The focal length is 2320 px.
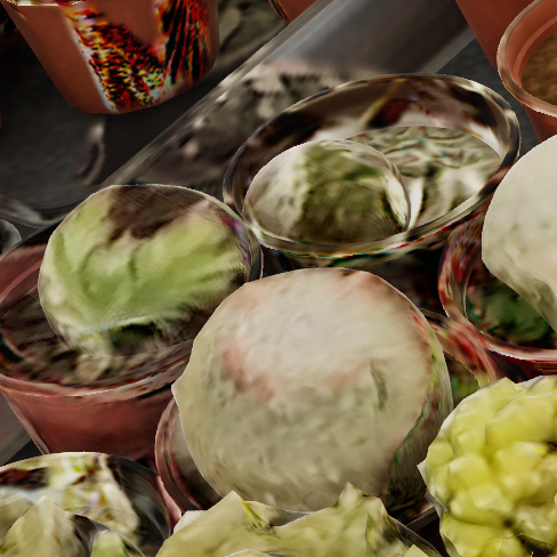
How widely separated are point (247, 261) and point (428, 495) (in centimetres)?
13.5

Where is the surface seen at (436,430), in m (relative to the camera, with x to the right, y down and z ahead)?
(0.043, 0.041, 0.626)

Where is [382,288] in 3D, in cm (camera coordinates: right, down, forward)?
(2.9, 0.3, 63.6)

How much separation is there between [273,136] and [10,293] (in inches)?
4.07

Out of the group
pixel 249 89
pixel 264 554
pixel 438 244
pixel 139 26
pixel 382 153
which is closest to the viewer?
pixel 264 554

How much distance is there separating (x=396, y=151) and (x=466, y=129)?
2.4 cm

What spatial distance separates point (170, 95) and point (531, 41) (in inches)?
8.05

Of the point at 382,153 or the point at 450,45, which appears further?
the point at 450,45

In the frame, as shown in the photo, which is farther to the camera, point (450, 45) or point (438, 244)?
point (450, 45)

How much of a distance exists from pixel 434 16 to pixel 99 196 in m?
0.240

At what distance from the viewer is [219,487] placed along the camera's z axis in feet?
2.085

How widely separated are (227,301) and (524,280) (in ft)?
0.285

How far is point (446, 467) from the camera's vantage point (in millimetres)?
581

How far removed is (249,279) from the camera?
2.292ft

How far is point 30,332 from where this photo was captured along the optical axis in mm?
727

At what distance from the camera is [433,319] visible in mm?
674

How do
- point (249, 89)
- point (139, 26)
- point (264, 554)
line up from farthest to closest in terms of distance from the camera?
point (139, 26), point (249, 89), point (264, 554)

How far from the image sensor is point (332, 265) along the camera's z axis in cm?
71.3

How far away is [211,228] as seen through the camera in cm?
70.7

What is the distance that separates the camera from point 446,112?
77.1 cm

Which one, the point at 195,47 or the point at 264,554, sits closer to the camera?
the point at 264,554

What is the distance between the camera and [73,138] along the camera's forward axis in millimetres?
942

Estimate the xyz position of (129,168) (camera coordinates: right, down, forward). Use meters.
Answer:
(-0.053, -0.040, 0.834)
